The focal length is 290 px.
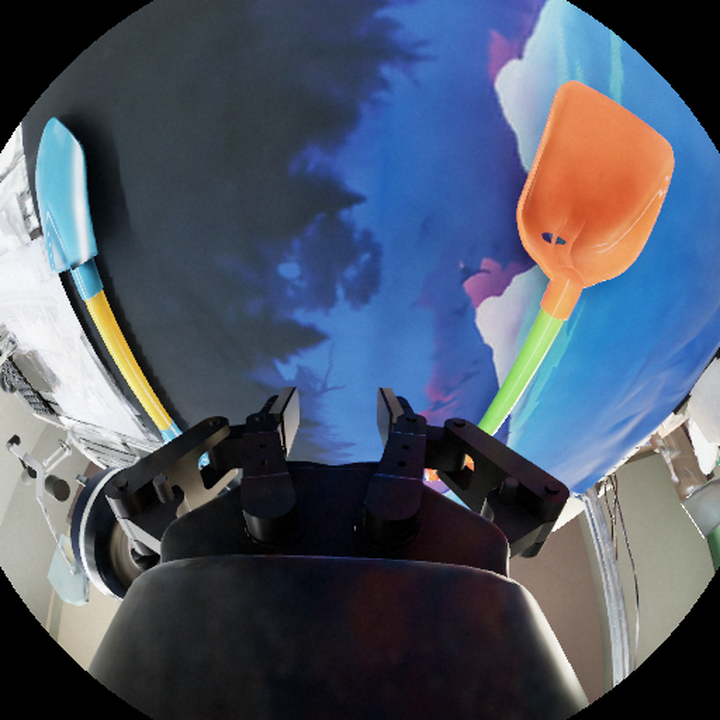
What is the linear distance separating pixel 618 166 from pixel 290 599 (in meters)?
0.203

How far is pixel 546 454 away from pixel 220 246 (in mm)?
451

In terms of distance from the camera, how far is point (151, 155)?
0.356 ft

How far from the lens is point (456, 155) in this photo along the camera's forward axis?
0.390ft

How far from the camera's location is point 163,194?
12.8 cm

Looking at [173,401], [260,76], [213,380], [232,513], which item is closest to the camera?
[232,513]

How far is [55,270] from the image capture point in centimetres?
12.3

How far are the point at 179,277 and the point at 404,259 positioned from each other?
15.4cm

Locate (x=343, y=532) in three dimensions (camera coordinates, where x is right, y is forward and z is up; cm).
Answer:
(-0.4, 5.6, -3.8)

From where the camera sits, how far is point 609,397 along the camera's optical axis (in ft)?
0.828

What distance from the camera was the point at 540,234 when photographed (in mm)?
143

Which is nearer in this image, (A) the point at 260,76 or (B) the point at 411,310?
(A) the point at 260,76

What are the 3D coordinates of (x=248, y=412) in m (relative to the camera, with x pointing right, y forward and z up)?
(-0.112, 0.268, -0.053)

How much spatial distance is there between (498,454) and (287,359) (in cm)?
17.3

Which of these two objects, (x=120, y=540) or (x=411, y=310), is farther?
(x=120, y=540)

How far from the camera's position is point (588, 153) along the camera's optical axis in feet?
0.278

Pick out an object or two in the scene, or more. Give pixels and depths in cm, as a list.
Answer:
- orange-green shovel (611, 203): 10.5 cm
- blue-yellow shovel (68, 241): 10.9 cm

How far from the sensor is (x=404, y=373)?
22.7 centimetres
